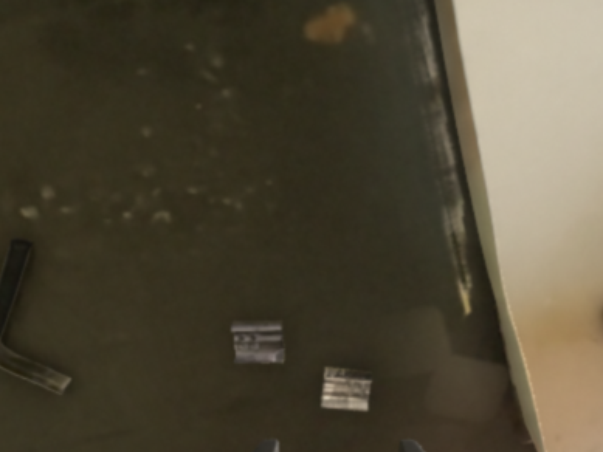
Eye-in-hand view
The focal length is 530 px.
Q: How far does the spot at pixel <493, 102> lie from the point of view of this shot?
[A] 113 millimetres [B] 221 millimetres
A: A
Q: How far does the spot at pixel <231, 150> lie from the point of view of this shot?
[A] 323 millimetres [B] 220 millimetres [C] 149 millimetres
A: C
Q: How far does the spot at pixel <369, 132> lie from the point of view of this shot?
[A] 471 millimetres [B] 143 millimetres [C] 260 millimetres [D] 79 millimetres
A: B
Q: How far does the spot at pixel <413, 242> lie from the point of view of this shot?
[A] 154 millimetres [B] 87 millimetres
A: A
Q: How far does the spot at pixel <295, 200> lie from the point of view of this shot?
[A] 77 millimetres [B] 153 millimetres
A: B
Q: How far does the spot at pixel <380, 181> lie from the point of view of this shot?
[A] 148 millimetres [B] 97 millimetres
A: A
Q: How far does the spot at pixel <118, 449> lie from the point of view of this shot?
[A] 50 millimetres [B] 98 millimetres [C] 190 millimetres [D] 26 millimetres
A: C
